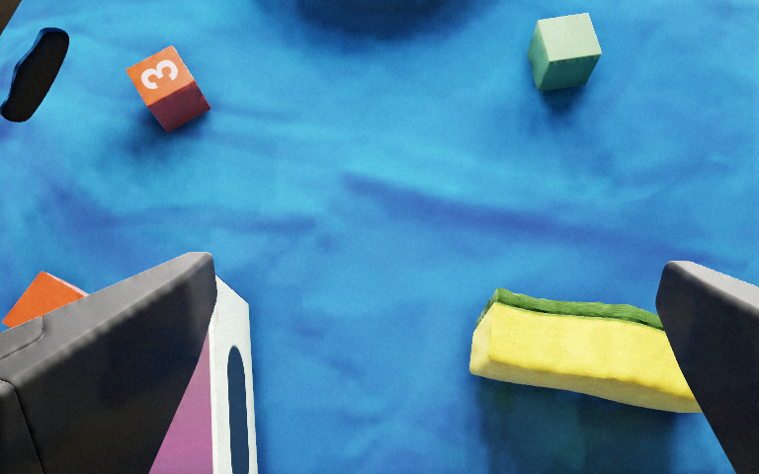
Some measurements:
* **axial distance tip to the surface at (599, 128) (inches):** 9.2
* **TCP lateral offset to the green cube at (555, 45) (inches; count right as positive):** 3.2
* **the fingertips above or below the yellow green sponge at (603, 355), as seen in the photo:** above
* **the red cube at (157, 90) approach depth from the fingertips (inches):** 8.5
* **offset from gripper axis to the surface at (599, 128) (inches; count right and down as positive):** 4.4, 1.1
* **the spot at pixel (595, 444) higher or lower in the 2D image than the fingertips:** lower
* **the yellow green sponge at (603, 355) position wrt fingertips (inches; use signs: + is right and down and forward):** 2.8, 3.0, 3.1
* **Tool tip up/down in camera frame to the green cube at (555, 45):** up
